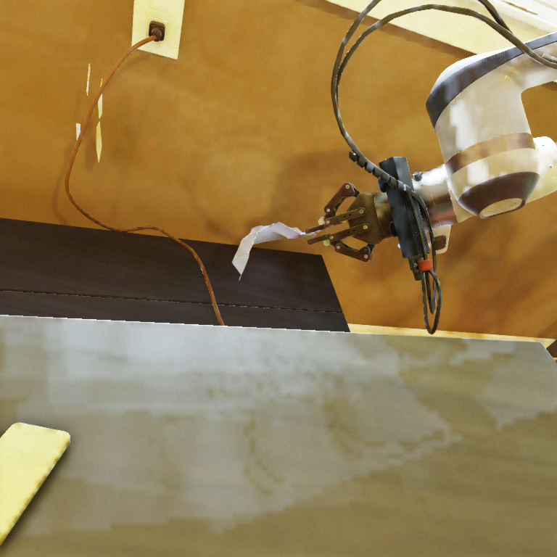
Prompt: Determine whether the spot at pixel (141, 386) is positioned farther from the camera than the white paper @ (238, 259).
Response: Nope

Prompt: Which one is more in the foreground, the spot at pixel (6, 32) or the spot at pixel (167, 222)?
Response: spot at pixel (6, 32)

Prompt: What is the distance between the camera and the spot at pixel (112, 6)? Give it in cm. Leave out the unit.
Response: 62.9

